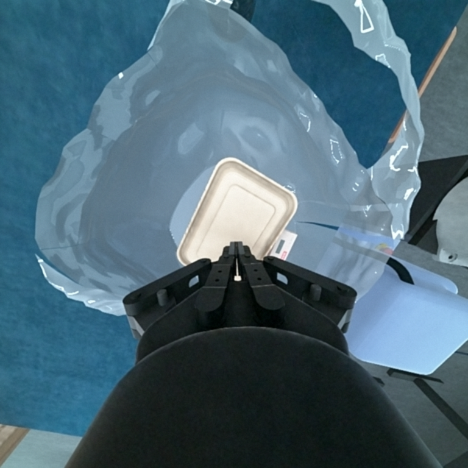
on the wrist cam picture how far up or down is the surface at (234, 168) from where the fingers aim
Give it in centimeters.
Up 9.3cm
on the wrist cam picture how far up or down is the surface at (388, 110) from where the fingers aim
Give it in centimeters.
Up 17.4cm
on the wrist cam picture how far up or down is the surface at (2, 209) from where the fingers aim
Give it in centimeters.
Up 3.4cm
What's the along-axis gap between the gripper tips and the surface at (234, 168) in centimeters?
5.8cm
For the surface at (388, 110), what's the left/right correction for the gripper in centimeters?
Right 21.6cm
